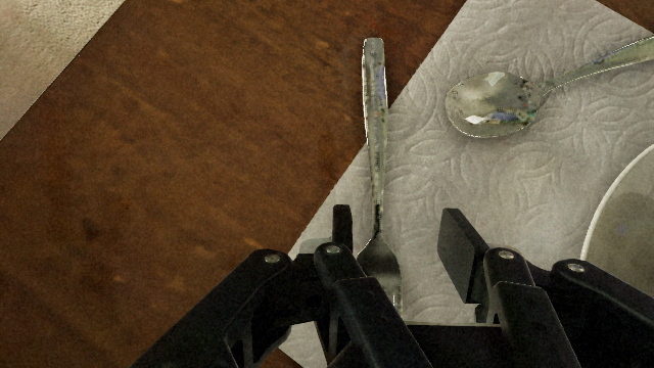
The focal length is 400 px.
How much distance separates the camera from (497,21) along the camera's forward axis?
24.9 cm

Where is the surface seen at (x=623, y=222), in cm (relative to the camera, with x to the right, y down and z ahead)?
(15.7, 2.0, 20.9)

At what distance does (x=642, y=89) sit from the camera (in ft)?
0.79

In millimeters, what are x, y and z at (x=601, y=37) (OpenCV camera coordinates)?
(171, -91, 247)

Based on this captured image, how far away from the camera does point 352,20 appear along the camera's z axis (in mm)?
250

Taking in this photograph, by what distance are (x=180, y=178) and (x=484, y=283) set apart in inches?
6.71

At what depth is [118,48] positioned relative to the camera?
243mm

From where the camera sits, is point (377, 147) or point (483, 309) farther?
point (377, 147)

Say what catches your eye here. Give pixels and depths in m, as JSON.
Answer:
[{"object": "spoon", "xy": [469, 105], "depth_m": 0.228}, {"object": "silver fork", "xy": [384, 265], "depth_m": 0.215}]

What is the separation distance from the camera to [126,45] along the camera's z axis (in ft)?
0.80

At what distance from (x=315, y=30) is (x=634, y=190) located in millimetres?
199

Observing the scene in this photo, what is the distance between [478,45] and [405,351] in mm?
221

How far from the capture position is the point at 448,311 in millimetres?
212

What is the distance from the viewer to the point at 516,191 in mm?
226

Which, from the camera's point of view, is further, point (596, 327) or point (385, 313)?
point (596, 327)

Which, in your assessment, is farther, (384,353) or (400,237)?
(400,237)

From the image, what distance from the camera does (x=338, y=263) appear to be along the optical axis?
0.377 feet

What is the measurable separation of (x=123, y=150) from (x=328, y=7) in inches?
6.01
